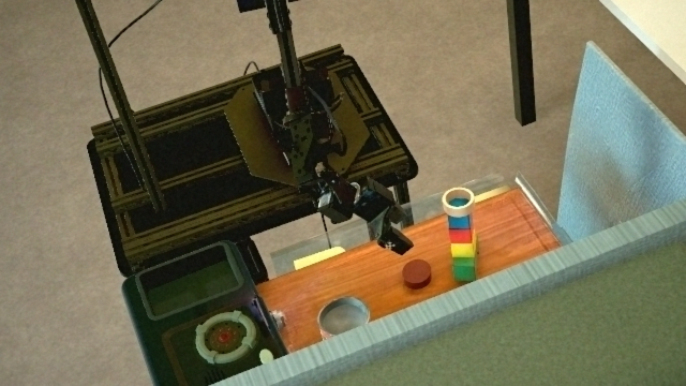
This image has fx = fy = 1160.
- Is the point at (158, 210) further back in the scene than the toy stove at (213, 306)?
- Yes
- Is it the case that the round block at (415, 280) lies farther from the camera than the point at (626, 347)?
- Yes
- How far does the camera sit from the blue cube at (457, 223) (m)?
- 1.57 meters
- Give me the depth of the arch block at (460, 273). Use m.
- 1.61 meters
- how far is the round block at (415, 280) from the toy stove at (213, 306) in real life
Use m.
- 0.28 meters
